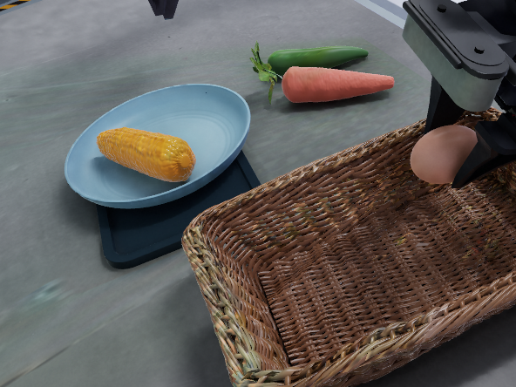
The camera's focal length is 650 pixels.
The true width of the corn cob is 1.7 in.
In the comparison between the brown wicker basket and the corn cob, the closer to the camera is the brown wicker basket.
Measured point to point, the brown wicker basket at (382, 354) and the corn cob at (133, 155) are 14.2 in apart.
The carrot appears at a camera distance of 28.3 in.
